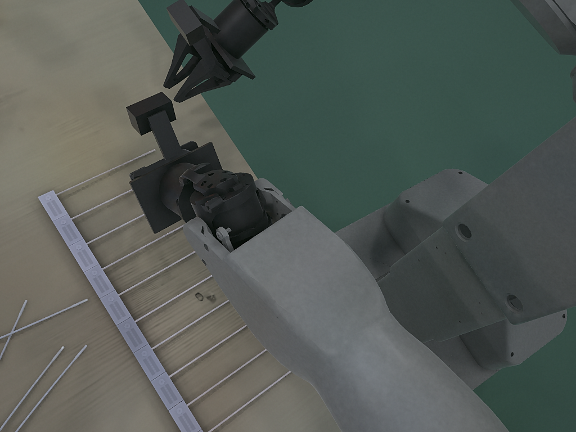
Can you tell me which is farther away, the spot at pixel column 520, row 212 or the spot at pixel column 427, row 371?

Farther: the spot at pixel column 520, row 212

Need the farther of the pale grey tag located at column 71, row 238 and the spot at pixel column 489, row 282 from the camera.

Farther: the spot at pixel column 489, row 282

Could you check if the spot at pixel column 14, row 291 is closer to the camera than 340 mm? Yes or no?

no

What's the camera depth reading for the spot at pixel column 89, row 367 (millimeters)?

It's roughly 625 mm from the lens.

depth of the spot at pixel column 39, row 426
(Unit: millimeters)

Roughly 592 mm.

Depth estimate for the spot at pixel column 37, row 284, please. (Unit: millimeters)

Roughly 648 mm.

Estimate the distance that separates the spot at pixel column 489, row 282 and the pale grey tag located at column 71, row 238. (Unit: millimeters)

That's roughly 579 mm.

